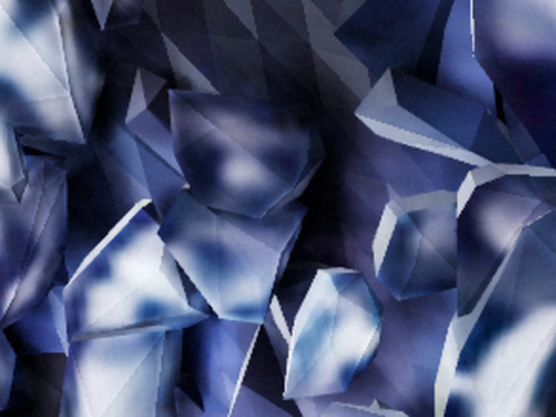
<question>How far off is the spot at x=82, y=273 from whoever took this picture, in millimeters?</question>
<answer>160</answer>
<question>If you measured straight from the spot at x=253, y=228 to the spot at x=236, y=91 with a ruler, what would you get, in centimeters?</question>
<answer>2.4</answer>
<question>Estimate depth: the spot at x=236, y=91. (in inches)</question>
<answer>6.2</answer>
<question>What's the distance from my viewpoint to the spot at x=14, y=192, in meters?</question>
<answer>0.166</answer>
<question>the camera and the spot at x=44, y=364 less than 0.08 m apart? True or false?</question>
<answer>False</answer>
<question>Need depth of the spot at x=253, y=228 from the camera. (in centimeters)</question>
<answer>14.4</answer>
